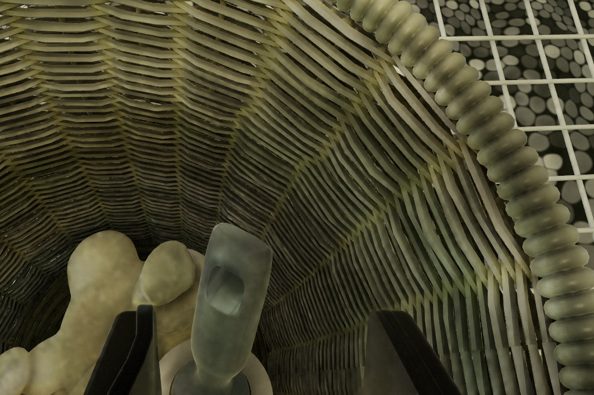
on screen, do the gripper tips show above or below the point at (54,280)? Below
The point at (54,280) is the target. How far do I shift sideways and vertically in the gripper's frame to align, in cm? Left by 13.5 centimetres, down by 11.3 centimetres
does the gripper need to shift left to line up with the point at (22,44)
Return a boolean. True
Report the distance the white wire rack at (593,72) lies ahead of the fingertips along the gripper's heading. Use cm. 21.3 centimetres
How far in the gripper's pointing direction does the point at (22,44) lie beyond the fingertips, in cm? 13.7 centimetres
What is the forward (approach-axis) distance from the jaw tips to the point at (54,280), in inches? 10.6 inches
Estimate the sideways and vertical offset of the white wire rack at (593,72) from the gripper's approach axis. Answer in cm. Right by 19.1 centimetres, up by 3.8 centimetres
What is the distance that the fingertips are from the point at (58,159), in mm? 219 millimetres
